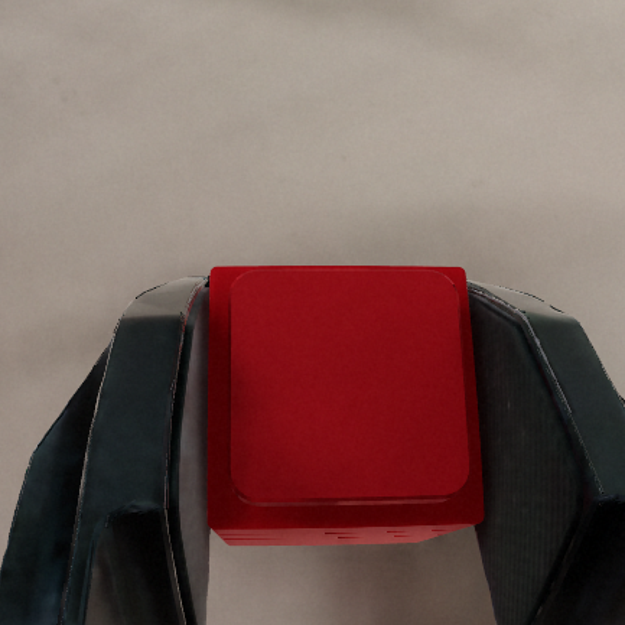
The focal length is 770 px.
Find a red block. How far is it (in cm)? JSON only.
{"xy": [312, 455], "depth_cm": 8.2}
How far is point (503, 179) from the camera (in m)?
0.162
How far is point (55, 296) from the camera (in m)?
0.155
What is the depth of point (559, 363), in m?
0.070
